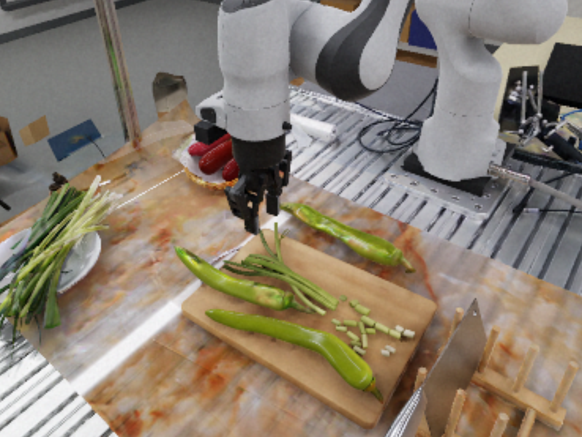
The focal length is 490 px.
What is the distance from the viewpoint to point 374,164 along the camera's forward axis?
1.136m

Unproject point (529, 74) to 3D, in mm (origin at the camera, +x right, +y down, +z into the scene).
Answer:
(608, -372, 1272)

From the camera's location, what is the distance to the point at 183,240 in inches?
36.85

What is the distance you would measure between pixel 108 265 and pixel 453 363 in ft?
1.944

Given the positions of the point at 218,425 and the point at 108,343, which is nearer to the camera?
the point at 218,425

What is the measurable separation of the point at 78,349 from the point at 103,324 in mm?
53

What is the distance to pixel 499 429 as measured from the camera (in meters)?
0.566

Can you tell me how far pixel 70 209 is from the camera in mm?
890

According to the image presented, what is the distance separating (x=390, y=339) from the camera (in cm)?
74.2

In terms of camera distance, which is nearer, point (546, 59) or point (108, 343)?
point (108, 343)

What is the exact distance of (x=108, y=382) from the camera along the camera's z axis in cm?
70.5

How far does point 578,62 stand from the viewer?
161.1 cm

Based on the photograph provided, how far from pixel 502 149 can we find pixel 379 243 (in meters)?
0.432

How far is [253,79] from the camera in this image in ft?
1.868

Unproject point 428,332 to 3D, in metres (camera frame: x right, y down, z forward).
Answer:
(0.205, 0.169, 0.776)

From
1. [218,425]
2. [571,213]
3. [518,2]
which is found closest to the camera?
[218,425]

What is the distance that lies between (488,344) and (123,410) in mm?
488

